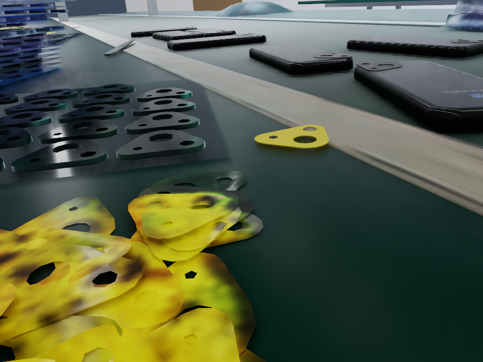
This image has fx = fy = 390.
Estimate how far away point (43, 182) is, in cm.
11.5
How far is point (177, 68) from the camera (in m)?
0.298
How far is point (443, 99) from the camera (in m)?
0.151
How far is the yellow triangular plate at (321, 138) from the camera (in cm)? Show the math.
Physical size ≈ 2.5 cm
Edge pixels: (255, 136), (328, 136)
Apparent size = 328 − 255 = 73 px
Depth = focal length × physical size ÷ apparent size = 390 × 2.5 ÷ 73 = 13.4 cm
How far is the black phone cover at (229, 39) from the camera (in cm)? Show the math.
Physical size ≈ 11.6 cm
Edge pixels: (167, 46), (265, 36)
Apparent size = √((265 − 167)² + (46 − 36)²) = 99 px
Depth = focal length × physical size ÷ apparent size = 390 × 11.6 ÷ 99 = 45.7 cm
